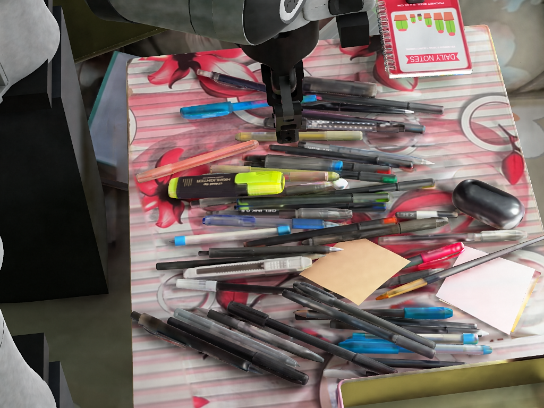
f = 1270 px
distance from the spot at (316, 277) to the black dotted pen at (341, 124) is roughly 0.20 m
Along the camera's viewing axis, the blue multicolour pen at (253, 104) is 1.41 m out.
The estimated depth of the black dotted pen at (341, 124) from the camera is 1.39 m.
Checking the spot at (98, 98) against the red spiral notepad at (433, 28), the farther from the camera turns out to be the spot at (98, 98).
